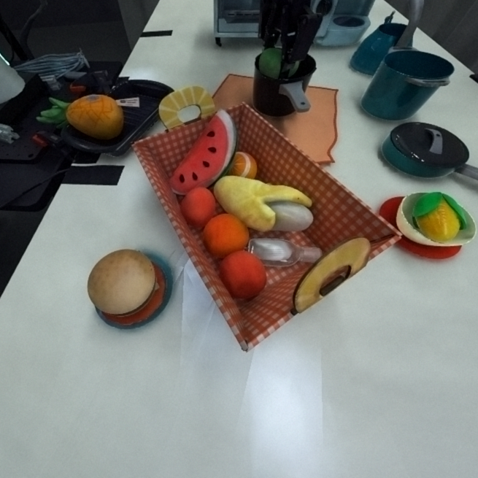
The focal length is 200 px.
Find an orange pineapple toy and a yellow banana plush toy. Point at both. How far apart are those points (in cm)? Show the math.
Orange pineapple toy: pixel (94, 119), depth: about 35.7 cm
Yellow banana plush toy: pixel (255, 206), depth: about 24.2 cm
Difference across the image: about 30.9 cm
Depth difference = 35.7 - 24.2 = 11.5 cm
Distance = sqrt(difference across the image^2 + depth difference^2) = sqrt(30.9^2 + 11.5^2) = 33.0 cm
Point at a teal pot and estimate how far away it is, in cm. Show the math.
Pixel: (411, 82)
Edge pixels: (377, 70), (428, 98)
Span in pixels = sqrt((428 - 377)^2 + (98 - 70)^2) = 58 px
Physical span: about 10.7 cm
Distance from the camera = focal length * physical span / span in pixels = 200 * 10.7 / 58 = 36.9 cm
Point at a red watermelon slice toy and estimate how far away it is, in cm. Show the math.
Pixel: (185, 178)
Edge pixels: (183, 196), (234, 124)
Span in pixels = sqrt((234 - 183)^2 + (196 - 124)^2) = 88 px
Physical span: about 12.1 cm
Distance from the camera = focal length * physical span / span in pixels = 200 * 12.1 / 88 = 27.5 cm
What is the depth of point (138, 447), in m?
0.19
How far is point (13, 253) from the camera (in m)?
1.18
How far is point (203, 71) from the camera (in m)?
0.56
